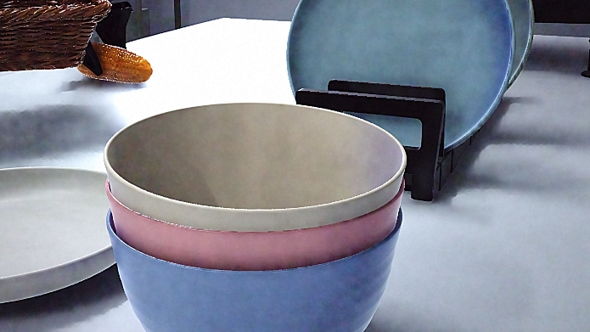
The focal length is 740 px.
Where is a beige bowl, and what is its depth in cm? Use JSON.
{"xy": [150, 168], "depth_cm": 39.1}
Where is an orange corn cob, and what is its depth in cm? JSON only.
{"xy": [130, 64], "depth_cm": 97.0}
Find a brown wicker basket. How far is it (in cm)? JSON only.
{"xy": [62, 19], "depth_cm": 71.5}
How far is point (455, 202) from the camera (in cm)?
56.4
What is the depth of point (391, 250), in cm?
33.2
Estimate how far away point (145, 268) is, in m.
0.311
